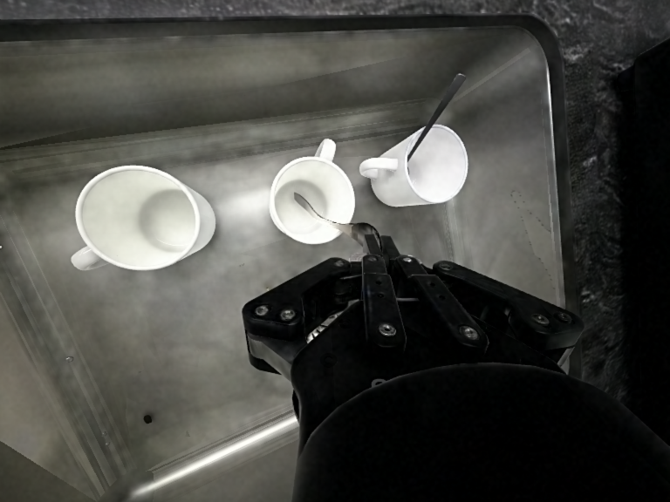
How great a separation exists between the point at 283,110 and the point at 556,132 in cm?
27.0

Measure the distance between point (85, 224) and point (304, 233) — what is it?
0.186 m

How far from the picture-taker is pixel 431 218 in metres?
0.358

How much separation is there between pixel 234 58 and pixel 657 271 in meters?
0.426

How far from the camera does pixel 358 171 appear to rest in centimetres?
31.8

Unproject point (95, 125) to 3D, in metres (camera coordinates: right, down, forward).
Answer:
(-0.195, -0.103, 0.195)

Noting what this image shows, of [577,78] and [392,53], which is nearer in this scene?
[392,53]

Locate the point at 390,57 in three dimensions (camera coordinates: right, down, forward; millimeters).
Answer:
(47, -166, 204)

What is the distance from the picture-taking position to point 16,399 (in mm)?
202

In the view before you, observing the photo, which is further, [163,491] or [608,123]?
[163,491]

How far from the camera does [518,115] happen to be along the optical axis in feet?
0.834

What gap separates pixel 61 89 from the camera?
15.1 cm

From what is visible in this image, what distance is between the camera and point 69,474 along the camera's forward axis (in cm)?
22.6

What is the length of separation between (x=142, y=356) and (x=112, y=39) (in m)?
0.284

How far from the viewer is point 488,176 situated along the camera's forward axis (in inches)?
11.92

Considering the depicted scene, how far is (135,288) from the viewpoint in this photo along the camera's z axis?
0.257 m

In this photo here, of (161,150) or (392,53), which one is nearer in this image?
(392,53)
